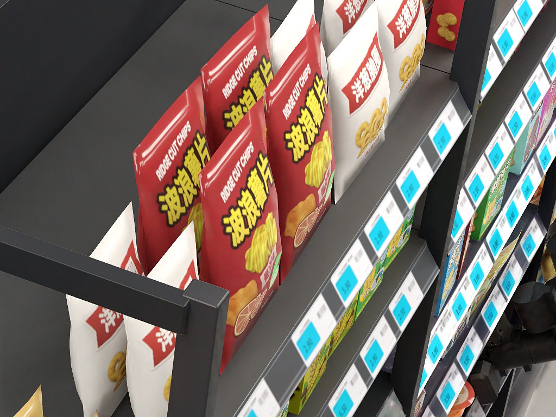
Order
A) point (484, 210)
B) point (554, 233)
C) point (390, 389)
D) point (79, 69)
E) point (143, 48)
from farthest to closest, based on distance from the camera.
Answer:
point (554, 233)
point (484, 210)
point (390, 389)
point (143, 48)
point (79, 69)

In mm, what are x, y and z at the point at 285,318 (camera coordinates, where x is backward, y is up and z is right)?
(-2035, -106, 7)

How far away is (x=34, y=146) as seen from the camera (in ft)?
7.21

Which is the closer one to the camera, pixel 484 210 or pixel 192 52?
pixel 192 52

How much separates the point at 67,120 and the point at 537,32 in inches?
37.36

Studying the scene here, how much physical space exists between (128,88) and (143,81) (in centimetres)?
2.3

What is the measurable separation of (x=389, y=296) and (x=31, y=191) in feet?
1.64

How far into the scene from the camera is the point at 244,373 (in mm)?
1961

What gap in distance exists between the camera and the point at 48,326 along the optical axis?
6.506 ft

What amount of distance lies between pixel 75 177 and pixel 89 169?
0.02 m

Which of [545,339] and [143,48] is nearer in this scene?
[143,48]

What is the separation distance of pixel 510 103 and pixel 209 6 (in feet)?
1.71

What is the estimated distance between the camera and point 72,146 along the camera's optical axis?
7.305 feet

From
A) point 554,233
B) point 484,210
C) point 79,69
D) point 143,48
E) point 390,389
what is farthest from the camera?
point 554,233

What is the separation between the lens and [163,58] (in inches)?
94.02

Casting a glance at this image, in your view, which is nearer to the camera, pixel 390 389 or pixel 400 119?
pixel 400 119

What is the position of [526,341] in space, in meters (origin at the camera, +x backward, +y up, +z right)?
(-3.337, -0.209, 0.391)

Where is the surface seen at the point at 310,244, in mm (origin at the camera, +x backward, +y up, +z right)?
(-2138, -36, 33)

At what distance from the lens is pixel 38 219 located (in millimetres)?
2116

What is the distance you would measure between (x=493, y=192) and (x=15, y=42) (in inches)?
41.32

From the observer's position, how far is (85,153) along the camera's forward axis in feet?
7.28

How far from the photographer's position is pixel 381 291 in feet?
8.07

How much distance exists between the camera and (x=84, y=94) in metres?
2.29
